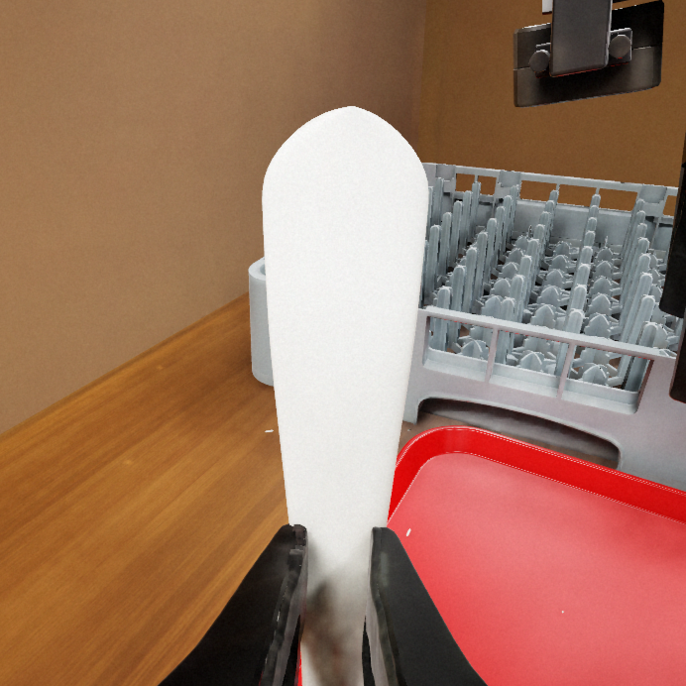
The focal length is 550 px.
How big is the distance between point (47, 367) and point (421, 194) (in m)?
0.481

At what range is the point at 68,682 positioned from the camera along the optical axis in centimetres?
28.1

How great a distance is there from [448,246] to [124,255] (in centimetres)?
36.2

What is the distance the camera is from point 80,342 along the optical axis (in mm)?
497

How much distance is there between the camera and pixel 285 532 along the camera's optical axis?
8.5 centimetres

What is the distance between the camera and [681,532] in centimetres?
35.7

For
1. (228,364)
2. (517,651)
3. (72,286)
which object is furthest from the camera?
(228,364)

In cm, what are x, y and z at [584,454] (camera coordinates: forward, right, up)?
(43.0, 18.9, -8.8)

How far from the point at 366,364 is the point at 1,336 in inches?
17.52

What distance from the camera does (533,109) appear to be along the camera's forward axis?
90.1cm

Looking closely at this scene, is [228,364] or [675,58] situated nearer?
[228,364]

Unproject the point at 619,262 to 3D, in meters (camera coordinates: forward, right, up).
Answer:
(0.737, 0.369, 0.107)

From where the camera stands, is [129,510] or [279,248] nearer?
[279,248]

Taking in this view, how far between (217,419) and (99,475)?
100 mm

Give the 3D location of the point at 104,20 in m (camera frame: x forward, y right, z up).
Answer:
(0.446, -0.189, 0.256)

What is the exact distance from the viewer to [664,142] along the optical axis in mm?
829

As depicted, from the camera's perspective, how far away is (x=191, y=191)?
569 mm

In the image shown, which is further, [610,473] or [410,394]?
[410,394]

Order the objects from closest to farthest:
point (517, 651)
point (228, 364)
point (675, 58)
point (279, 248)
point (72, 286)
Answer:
point (279, 248) < point (517, 651) < point (72, 286) < point (228, 364) < point (675, 58)

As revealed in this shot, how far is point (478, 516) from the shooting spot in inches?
14.52

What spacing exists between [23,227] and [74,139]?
83 millimetres

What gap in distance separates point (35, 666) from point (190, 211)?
0.419 metres

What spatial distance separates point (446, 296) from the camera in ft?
1.523
